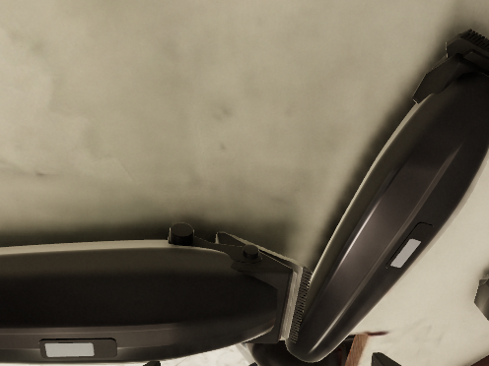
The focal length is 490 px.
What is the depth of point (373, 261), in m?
0.204
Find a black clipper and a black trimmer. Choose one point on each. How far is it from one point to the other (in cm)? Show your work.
Black clipper: at (3, 305), depth ≈ 16.8 cm
Black trimmer: at (455, 111), depth ≈ 17.6 cm
Difference in the image plane ≈ 17.4 cm
Depth difference = 17.6 − 16.8 = 0.8 cm
Straight-line distance = √(difference in the image plane² + depth difference²) = √(17.4² + 0.8²) = 17.4 cm
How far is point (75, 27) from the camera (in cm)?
15.4
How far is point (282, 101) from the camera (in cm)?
18.5
